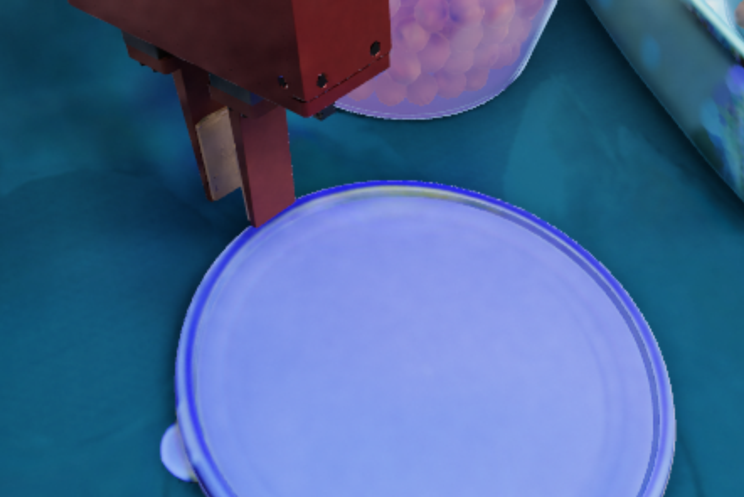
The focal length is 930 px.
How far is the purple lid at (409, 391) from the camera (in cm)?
38.8
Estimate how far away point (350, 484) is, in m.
0.36
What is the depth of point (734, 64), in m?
0.44
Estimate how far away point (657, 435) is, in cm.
38.3
